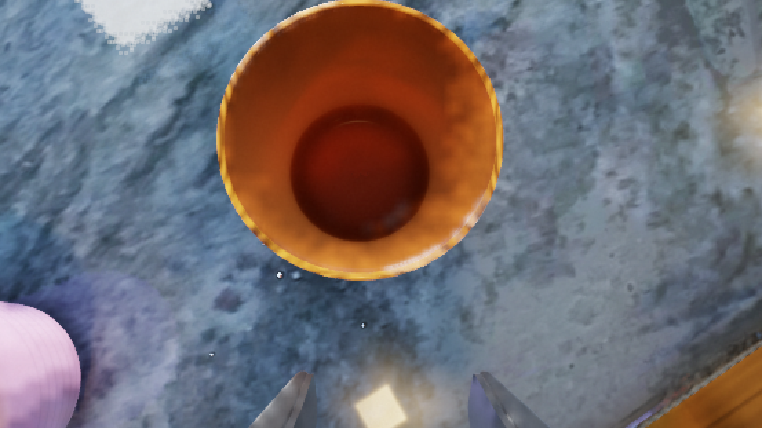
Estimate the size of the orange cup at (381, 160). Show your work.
Actual size ~ 7.7 cm
Endpoints: (259, 38), (460, 239)
Size in pixels = sqrt((460 - 259)**2 + (239 - 38)**2) = 284 px
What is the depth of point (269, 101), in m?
0.196
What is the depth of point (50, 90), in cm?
25.1
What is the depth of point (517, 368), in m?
0.237
